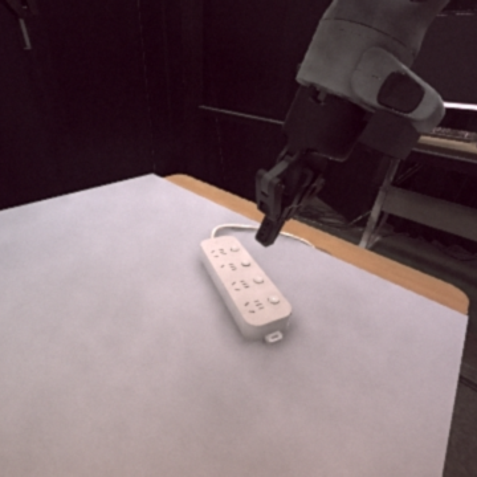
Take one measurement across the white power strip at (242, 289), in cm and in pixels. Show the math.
Real size ≈ 7.3 cm
Edges: (224, 300), (267, 276)
Size in the image = sqrt((267 - 224)^2 + (300 - 276)^2) = 49 px
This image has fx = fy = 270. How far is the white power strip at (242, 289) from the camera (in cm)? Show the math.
Distance from the camera = focal length * real size / size in the image = 270 * 7.3 / 49 = 40.2 cm
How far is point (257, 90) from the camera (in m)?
1.65
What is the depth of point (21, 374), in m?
0.29
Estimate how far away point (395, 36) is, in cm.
20.0
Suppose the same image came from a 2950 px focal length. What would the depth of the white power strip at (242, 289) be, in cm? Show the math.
Distance from the camera = focal length * real size / size in the image = 2950 * 7.3 / 49 = 439.5 cm
